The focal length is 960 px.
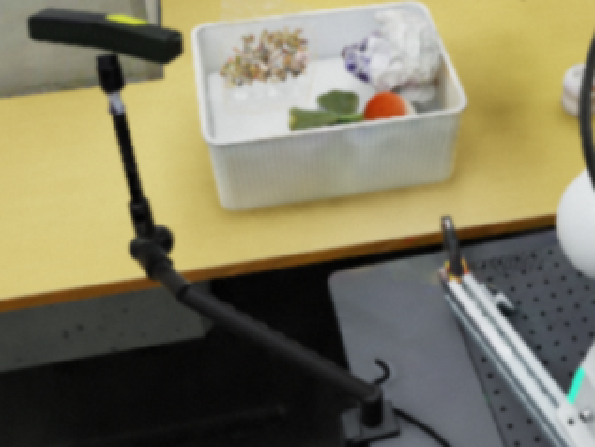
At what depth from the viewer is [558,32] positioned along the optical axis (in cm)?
174.8

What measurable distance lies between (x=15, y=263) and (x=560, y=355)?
774mm

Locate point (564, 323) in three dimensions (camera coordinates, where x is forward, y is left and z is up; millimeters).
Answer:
(1271, -358, -136)

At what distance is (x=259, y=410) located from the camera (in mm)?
2118

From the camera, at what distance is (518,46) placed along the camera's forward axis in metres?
1.728

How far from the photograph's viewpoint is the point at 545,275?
133.2cm

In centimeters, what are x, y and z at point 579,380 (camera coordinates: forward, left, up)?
(108.5, -32.2, -18.1)

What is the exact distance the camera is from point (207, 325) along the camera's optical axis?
226.3 centimetres

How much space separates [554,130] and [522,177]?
13.1 cm

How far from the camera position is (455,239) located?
4.425 feet

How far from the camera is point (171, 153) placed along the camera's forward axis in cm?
158.9

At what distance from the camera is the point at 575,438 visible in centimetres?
109.7

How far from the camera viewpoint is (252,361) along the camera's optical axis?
7.241ft

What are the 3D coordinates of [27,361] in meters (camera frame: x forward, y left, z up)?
(2.240, 0.578, -0.296)
